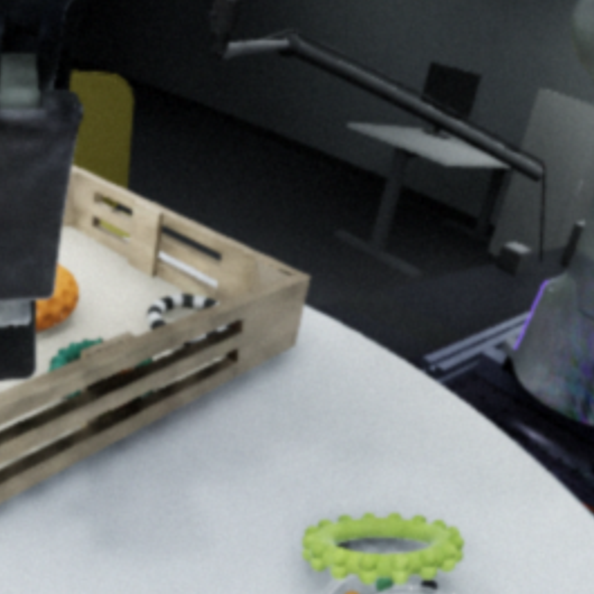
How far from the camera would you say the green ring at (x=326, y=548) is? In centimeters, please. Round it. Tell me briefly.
Roughly 24 centimetres from the viewpoint.
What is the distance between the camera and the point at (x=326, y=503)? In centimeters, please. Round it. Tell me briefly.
Maybe 30 centimetres.
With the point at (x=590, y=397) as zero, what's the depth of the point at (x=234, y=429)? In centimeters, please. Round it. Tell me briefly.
Depth difference is -16 centimetres.
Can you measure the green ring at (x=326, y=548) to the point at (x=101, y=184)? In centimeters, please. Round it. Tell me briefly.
approx 36 centimetres
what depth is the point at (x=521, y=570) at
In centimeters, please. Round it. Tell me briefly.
Maybe 27 centimetres.
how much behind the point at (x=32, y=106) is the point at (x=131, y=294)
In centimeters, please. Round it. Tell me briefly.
Approximately 32 centimetres.
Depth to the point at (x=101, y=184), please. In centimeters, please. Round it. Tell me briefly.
It's about 49 centimetres away.
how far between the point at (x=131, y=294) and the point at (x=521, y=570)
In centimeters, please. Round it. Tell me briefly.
Straight line: 31 centimetres.
